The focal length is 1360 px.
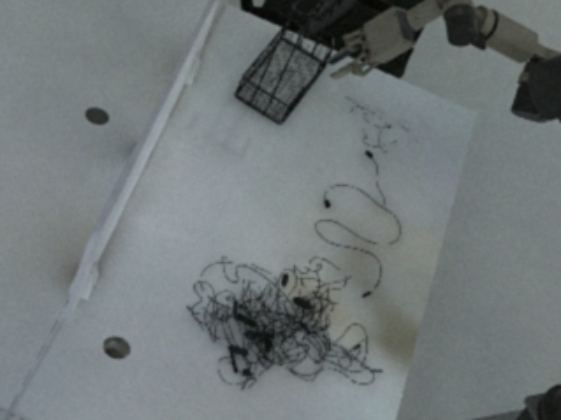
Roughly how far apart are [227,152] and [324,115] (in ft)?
0.888

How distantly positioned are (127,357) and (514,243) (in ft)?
6.197

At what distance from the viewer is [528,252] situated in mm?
3900

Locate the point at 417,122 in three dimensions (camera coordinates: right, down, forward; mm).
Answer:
(295, -189, 2927)

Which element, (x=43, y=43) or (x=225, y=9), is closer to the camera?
(x=43, y=43)

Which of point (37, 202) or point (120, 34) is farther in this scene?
point (120, 34)

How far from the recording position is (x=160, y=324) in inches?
92.00

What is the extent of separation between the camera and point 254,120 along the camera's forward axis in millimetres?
2764

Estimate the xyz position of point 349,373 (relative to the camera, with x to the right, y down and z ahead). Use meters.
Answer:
(0.121, 0.289, 2.396)

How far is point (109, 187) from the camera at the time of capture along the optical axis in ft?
8.248

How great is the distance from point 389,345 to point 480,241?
1451 millimetres

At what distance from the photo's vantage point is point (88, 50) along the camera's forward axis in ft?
9.013

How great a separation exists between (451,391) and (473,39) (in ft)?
3.821

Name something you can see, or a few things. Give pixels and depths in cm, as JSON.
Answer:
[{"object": "white desk divider panel", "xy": [148, 136], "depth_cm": 233.2}]

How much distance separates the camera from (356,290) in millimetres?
2536

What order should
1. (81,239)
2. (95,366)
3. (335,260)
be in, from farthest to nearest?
1. (335,260)
2. (81,239)
3. (95,366)

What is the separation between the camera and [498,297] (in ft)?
12.254

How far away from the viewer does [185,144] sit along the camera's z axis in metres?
2.652
